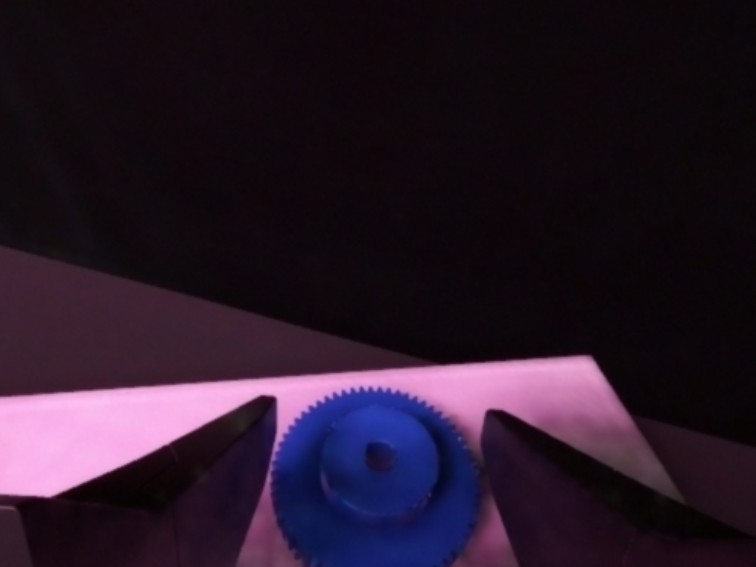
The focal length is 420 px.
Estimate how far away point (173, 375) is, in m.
0.164
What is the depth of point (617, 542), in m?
0.061
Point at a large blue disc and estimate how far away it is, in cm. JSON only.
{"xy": [404, 517], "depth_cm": 11.2}
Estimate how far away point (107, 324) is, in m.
0.180
